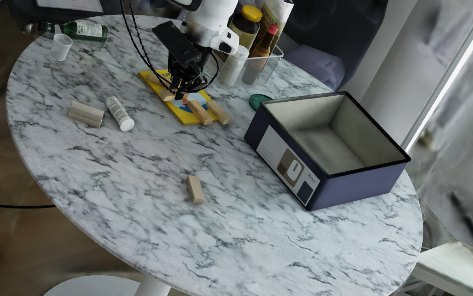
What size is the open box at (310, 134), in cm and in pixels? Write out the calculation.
True size ≈ 32.7 cm
Endpoints: (277, 99), (371, 196)
Size in the image = √((371 - 277)² + (196 - 99)²) = 135 px
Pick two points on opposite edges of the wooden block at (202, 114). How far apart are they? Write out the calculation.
True size ≈ 7.7 cm
Endpoints: (190, 100), (210, 123)
Size in the image = √((210 - 190)² + (123 - 100)²) = 30 px
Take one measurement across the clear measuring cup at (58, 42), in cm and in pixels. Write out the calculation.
True size ≈ 4.4 cm
Endpoints: (52, 41), (71, 45)
Size in the image = √((71 - 52)² + (45 - 41)²) = 19 px
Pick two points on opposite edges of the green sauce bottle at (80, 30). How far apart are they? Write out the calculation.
True size ≈ 15.8 cm
Endpoints: (46, 27), (108, 34)
Size in the image = √((108 - 46)² + (34 - 27)²) = 62 px
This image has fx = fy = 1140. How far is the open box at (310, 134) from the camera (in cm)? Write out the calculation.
Distance from the camera = focal length × true size / size in the image = 1140 × 32.7 / 135 = 276.1 cm
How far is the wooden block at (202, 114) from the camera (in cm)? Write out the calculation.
Distance from the camera = focal length × true size / size in the image = 1140 × 7.7 / 30 = 292.6 cm
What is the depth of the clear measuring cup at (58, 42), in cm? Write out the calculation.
Distance from the camera = focal length × true size / size in the image = 1140 × 4.4 / 19 = 264.0 cm
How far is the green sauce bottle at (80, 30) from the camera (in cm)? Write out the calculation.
Distance from the camera = focal length × true size / size in the image = 1140 × 15.8 / 62 = 290.5 cm
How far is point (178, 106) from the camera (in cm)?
273.9
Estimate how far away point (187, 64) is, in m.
2.56
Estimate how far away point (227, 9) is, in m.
2.56
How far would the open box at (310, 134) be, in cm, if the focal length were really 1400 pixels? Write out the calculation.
Distance from the camera = focal length × true size / size in the image = 1400 × 32.7 / 135 = 339.1 cm
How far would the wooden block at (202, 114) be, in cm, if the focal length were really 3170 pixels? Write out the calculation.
Distance from the camera = focal length × true size / size in the image = 3170 × 7.7 / 30 = 813.6 cm
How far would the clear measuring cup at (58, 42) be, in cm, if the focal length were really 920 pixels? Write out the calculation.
Distance from the camera = focal length × true size / size in the image = 920 × 4.4 / 19 = 213.1 cm
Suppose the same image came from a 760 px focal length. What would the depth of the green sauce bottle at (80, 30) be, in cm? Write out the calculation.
Distance from the camera = focal length × true size / size in the image = 760 × 15.8 / 62 = 193.7 cm
